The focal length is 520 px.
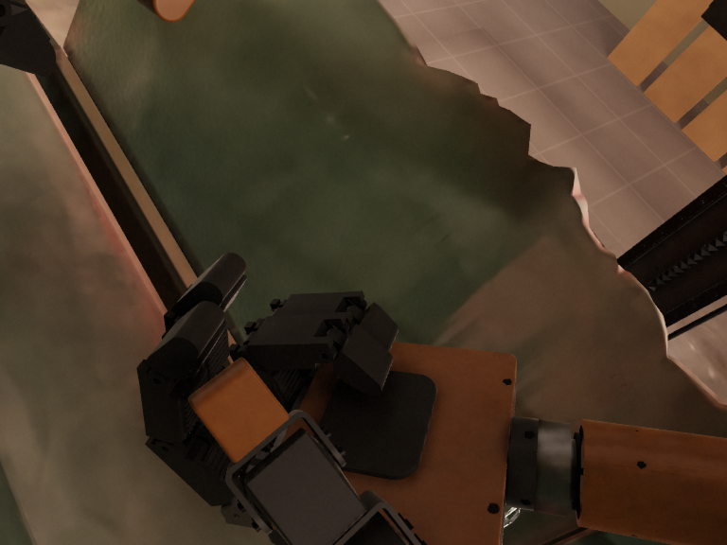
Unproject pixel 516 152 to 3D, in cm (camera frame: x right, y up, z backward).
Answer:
(13.7, 10.7, -47.0)

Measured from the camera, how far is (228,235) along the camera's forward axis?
689 millimetres

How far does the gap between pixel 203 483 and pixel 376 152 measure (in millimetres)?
380

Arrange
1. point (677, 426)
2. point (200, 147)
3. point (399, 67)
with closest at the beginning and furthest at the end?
point (677, 426)
point (399, 67)
point (200, 147)

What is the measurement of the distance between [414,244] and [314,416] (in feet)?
0.91

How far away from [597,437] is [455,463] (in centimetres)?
6.8

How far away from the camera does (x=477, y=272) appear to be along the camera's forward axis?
1.646 feet

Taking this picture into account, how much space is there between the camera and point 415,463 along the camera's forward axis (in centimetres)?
25.8

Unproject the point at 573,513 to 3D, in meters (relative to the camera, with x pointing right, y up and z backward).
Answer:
(0.189, -0.217, -0.473)

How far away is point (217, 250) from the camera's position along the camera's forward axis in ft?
2.31

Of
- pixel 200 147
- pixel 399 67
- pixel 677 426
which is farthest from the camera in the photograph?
pixel 200 147

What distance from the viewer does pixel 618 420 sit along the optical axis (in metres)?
0.44

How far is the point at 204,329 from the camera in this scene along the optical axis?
21.2 cm

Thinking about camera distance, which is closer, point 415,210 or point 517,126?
point 517,126

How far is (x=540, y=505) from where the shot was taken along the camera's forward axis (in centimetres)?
25.2

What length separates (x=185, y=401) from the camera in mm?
233

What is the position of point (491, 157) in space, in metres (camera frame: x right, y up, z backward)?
(0.118, 0.106, -0.483)

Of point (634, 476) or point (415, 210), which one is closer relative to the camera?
point (634, 476)

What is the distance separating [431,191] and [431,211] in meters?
0.02

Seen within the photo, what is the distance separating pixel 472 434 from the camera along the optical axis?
27.1 centimetres

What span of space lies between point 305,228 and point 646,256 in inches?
24.72

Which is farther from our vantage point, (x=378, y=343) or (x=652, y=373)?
(x=652, y=373)

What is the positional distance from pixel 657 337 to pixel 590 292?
2.40 inches
